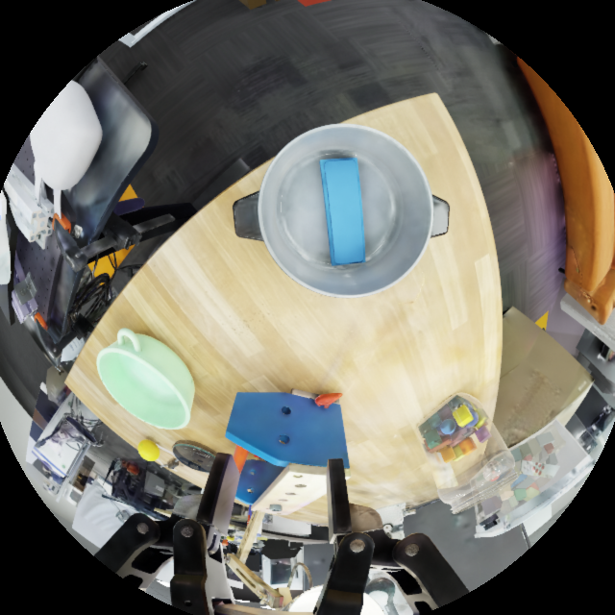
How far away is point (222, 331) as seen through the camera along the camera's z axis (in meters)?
0.247

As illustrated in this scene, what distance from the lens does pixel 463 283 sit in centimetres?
22.4

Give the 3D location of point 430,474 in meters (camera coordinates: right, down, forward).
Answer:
(0.401, 0.542, 0.516)

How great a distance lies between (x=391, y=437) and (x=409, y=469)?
0.249 m

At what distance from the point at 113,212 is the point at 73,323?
26.9 centimetres

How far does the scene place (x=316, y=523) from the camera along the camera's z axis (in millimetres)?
822

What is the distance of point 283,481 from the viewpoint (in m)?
0.195

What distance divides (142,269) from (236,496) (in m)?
0.395

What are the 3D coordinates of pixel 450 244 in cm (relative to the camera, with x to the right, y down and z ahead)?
(15.4, -6.8, 20.4)

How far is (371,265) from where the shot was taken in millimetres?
198

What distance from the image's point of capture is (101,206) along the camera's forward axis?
6.68 inches

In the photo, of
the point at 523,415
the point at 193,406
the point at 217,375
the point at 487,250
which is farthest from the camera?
the point at 523,415

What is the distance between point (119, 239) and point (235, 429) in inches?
11.37

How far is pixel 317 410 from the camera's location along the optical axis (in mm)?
267

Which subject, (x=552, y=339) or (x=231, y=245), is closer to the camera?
(x=231, y=245)

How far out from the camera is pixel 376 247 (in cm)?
20.4

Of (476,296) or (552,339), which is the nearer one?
(476,296)
